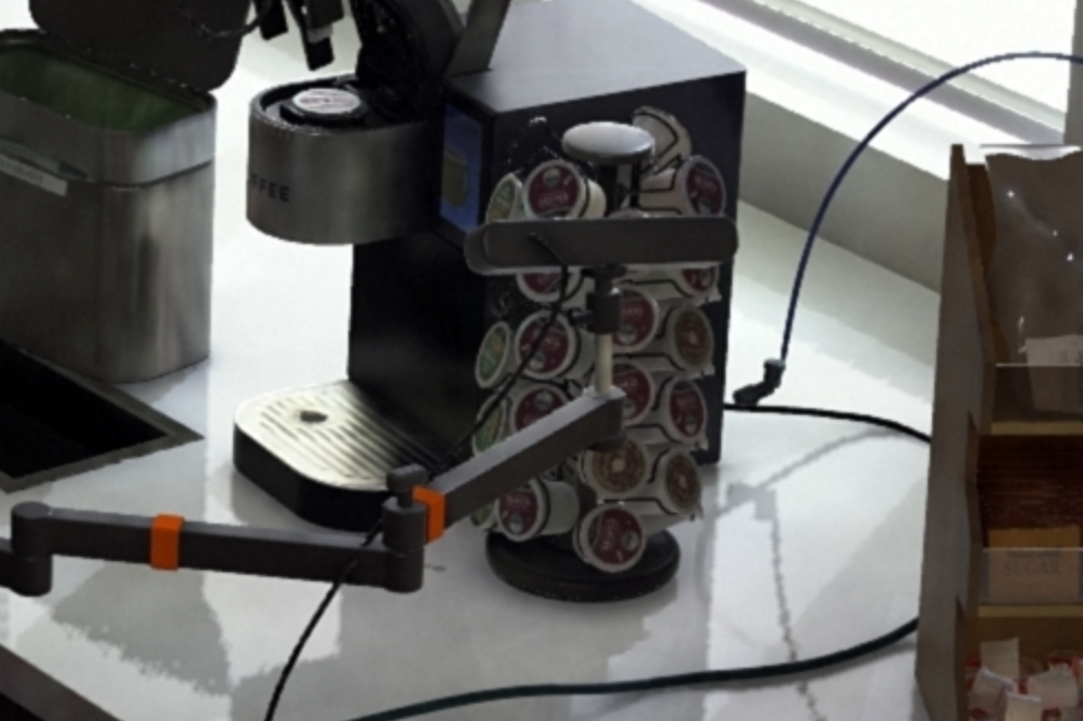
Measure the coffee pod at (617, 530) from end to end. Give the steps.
Actual size ≈ 5.1 cm
Opposite edges: (588, 561), (636, 512)
Size in pixels = sqrt((636 - 588)^2 + (561 - 512)^2) = 69 px
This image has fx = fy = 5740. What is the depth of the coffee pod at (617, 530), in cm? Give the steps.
Distance from the camera = focal length * actual size / size in pixels = 5740 * 5.1 / 69 = 424.3 cm
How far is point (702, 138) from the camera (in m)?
4.341
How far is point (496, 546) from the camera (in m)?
4.265
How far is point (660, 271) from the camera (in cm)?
414.8
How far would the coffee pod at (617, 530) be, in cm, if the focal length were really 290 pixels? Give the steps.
Distance from the camera = focal length * actual size / size in pixels = 290 * 5.1 / 69 = 21.4 cm
